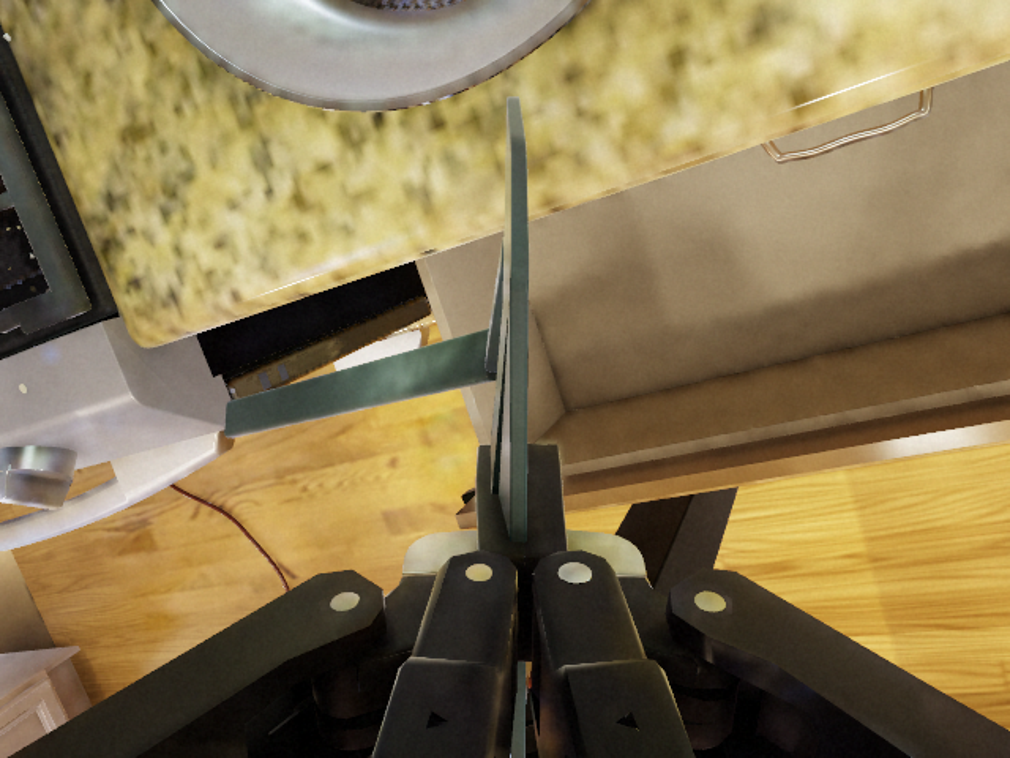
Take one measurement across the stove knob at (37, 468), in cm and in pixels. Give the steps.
Physical size: about 4.1 cm
Edges: (34, 506), (39, 445)
Size in the image = sqrt((39 - 34)^2 + (506 - 445)^2) = 61 px
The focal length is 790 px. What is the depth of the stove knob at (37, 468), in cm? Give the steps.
Distance = focal length * physical size / size in the image = 790 * 4.1 / 61 = 53.1 cm
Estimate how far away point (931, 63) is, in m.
0.271
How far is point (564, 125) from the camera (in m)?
0.324
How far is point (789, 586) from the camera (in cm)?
130.4
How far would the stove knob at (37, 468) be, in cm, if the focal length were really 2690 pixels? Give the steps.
Distance = focal length * physical size / size in the image = 2690 * 4.1 / 61 = 180.8 cm
